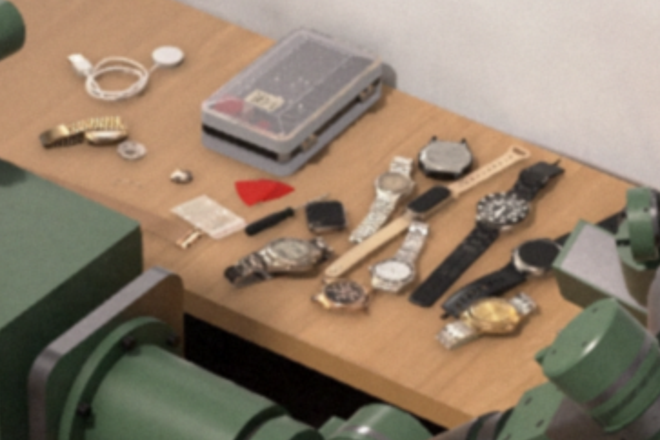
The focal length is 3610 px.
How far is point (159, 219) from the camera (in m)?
3.090
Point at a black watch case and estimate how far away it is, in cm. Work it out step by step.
Location: (444, 157)
Edges: (418, 159), (472, 159)
Apparent size = 472 − 418 = 54 px
Real size ≈ 4.8 cm
Distance = focal length × real size / apparent size = 3610 × 4.8 / 54 = 320.9 cm
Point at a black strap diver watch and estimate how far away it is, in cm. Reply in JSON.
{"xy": [491, 208], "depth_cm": 312.1}
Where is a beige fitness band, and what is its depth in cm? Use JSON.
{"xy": [450, 193], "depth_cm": 313.6}
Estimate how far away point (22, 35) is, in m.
2.492
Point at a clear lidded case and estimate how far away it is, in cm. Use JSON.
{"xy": [284, 135], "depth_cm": 313.1}
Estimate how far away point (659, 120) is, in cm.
313.9
